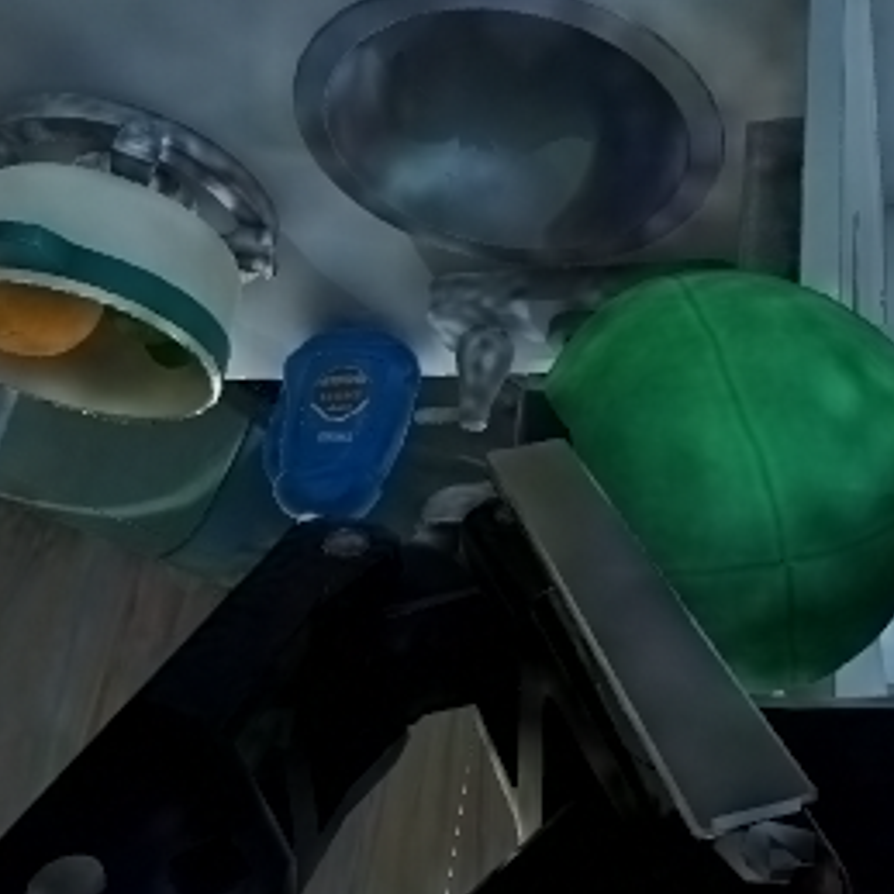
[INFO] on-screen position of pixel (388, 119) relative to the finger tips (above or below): Above.
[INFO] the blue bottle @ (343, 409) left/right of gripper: Left.
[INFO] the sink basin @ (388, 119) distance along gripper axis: 32.1 cm.
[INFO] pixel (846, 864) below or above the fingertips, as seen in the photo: Below.
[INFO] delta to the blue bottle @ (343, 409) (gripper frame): Left by 12.5 cm, down by 14.8 cm, forward by 35.3 cm.
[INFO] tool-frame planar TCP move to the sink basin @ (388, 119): Left by 9.2 cm, up by 0.2 cm.
